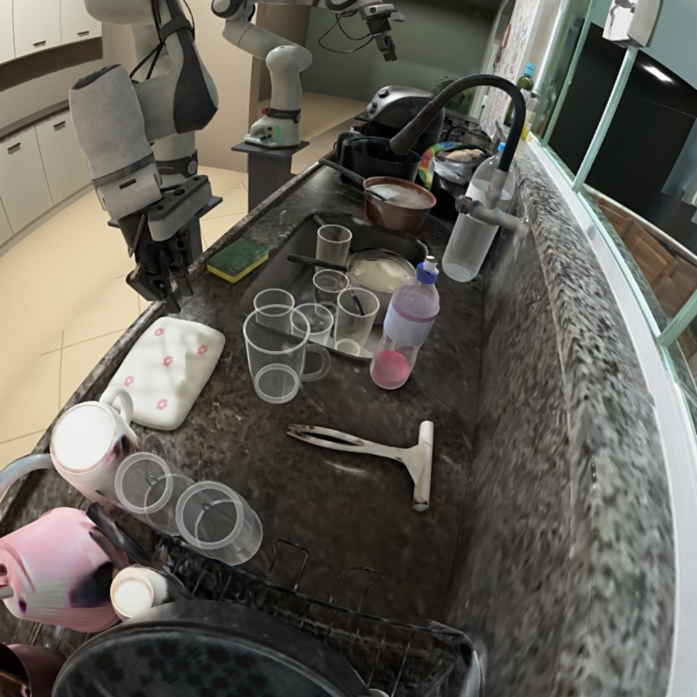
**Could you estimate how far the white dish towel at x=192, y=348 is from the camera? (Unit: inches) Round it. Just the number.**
21

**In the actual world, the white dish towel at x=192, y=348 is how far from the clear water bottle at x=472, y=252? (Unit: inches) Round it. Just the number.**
22

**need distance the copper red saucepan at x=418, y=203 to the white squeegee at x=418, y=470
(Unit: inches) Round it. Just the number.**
28

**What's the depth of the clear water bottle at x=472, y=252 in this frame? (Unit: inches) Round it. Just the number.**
27

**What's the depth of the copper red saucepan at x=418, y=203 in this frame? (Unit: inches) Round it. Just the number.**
35

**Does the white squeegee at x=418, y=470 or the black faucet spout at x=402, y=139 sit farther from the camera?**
black faucet spout

